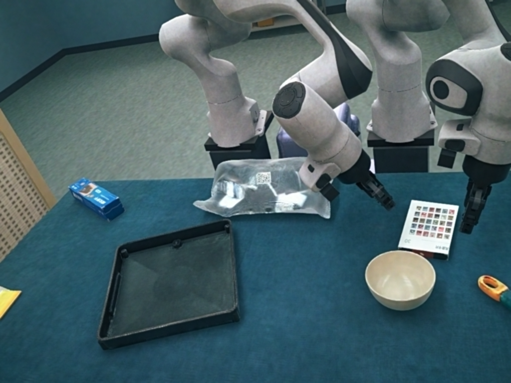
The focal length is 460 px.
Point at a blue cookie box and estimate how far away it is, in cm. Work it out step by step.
Pixel: (109, 204)
Endpoints: (89, 209), (103, 188)
Size in the image = √((103 − 89)² + (209 − 188)²) = 25 px
Real size ≈ 7.4 cm
Distance = focal length × real size ÷ size in the image = 460 × 7.4 ÷ 25 = 136.2 cm
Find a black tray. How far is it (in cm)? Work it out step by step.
Pixel: (147, 274)
Endpoints: (105, 297), (235, 269)
Size in the image = √((235 − 105)² + (297 − 269)²) = 133 px
Real size ≈ 28.0 cm
Distance = focal length × real size ÷ size in the image = 460 × 28.0 ÷ 133 = 96.8 cm
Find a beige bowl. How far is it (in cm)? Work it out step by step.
Pixel: (410, 288)
Endpoints: (366, 268), (432, 290)
Size in the image = √((432 − 366)² + (290 − 268)²) = 70 px
Real size ≈ 12.0 cm
Distance = focal length × real size ÷ size in the image = 460 × 12.0 ÷ 70 = 78.9 cm
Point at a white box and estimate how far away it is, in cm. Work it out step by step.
Pixel: (432, 218)
Endpoints: (404, 224), (452, 233)
Size in the image = √((452 − 404)² + (233 − 224)²) = 49 px
Real size ≈ 9.5 cm
Distance = focal length × real size ÷ size in the image = 460 × 9.5 ÷ 49 = 89.2 cm
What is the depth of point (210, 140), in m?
1.457
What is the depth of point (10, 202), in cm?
139.6
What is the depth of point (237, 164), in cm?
121.9
